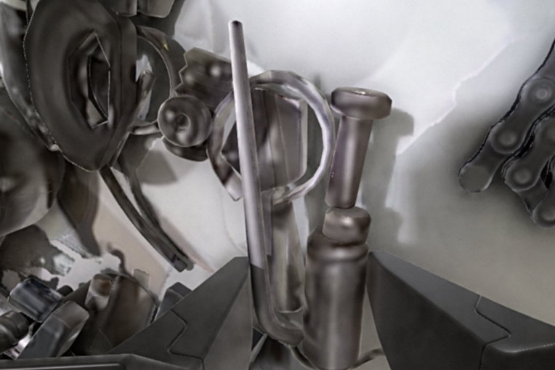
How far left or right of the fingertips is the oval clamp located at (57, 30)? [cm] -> Left: 6.6 centimetres.
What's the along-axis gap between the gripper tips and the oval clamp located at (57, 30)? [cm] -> About 4.0 centimetres.
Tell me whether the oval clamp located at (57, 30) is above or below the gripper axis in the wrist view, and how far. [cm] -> Up: 5.7 centimetres.
